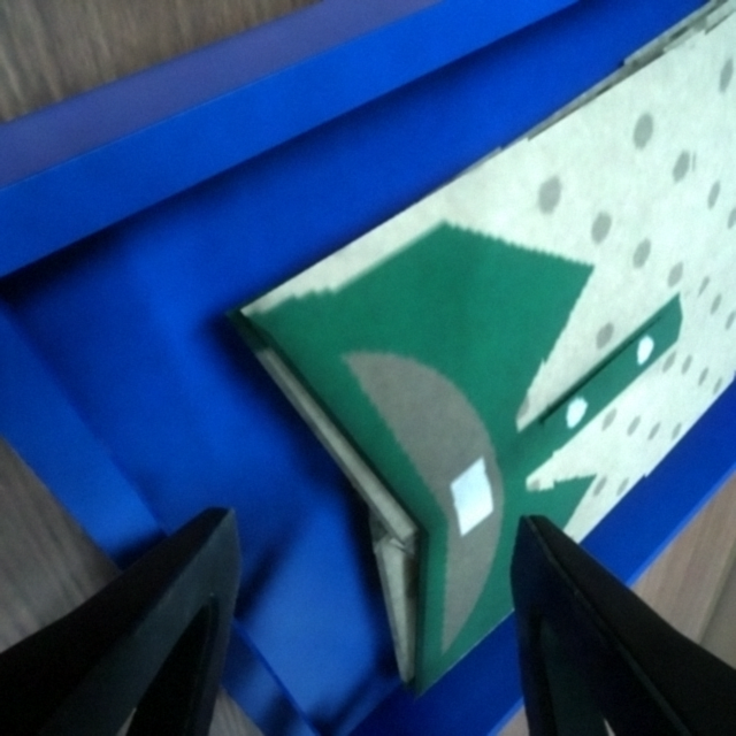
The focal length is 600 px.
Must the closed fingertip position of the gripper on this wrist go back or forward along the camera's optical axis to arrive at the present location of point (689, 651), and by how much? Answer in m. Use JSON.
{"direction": "back", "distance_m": 0.040}

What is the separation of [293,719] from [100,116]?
0.124 meters

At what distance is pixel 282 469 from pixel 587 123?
0.359 ft

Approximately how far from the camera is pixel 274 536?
0.515ft

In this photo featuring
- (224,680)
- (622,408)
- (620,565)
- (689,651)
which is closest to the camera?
(689,651)

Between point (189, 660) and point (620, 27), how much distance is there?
18.1 centimetres

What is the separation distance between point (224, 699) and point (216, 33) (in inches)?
6.87

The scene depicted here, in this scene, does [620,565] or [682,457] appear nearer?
[620,565]

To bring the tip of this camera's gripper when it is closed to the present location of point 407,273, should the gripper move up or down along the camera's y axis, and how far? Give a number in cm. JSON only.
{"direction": "up", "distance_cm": 4.8}

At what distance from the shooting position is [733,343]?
262 millimetres

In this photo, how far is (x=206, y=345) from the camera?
0.123 metres

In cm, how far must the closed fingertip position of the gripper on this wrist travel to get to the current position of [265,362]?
4.0

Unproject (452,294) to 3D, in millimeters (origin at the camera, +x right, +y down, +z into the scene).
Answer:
(18, -16, 131)

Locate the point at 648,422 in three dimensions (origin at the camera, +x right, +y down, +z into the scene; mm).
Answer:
(105, 20, 225)

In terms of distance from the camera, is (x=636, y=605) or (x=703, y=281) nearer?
(x=636, y=605)

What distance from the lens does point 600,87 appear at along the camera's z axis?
0.163 meters

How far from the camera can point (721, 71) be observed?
0.163m

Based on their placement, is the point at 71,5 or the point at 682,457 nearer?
the point at 71,5

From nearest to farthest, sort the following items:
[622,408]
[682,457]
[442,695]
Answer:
[622,408] < [442,695] < [682,457]

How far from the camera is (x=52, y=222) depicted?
6.5 centimetres

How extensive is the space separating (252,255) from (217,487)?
0.055 meters

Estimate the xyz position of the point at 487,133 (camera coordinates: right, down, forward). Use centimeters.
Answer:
(2.9, -5.8, 14.8)

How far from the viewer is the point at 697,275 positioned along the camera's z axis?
0.202m

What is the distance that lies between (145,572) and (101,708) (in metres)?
0.020

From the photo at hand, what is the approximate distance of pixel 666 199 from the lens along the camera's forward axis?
170 millimetres

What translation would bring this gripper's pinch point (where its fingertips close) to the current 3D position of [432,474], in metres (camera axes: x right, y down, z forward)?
(0.015, -0.002, 0.052)

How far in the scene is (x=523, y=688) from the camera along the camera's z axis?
90 mm
